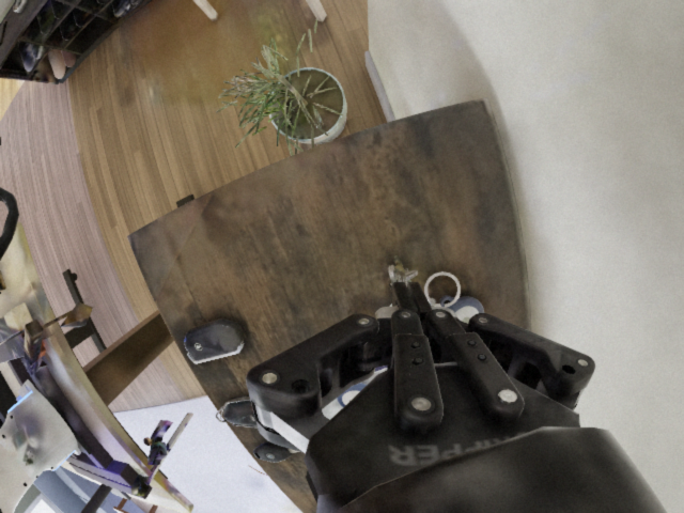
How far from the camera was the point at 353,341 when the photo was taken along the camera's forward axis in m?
0.109

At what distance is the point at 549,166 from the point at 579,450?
0.188 meters

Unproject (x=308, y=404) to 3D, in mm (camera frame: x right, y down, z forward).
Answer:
(-9, 42, 76)

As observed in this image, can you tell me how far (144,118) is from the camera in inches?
37.11

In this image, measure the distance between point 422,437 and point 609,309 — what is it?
0.155 meters

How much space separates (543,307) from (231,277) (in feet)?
0.935

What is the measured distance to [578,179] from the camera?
132 millimetres

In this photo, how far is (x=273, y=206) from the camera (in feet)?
0.763

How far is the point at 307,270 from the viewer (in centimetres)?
24.5

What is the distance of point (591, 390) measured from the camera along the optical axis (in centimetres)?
15.2

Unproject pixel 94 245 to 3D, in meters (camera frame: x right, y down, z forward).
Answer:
(-1.233, -0.056, 1.131)

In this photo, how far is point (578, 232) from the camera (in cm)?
14.8

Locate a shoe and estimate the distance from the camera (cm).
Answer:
(60, 72), 80.8 cm

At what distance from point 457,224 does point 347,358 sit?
14.8cm

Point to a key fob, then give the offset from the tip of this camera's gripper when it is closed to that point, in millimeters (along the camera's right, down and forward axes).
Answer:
[219, 336], offset (-150, 50, 85)

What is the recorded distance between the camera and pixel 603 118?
0.303 feet

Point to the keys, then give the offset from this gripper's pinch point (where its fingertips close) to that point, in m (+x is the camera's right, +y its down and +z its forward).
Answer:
(404, 276), offset (0.000, -0.012, 0.000)

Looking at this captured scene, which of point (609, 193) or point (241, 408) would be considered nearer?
point (609, 193)

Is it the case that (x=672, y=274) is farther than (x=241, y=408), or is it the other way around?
(x=241, y=408)

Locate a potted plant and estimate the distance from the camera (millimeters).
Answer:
(312, 98), 689 millimeters

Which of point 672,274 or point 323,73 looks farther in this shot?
point 323,73
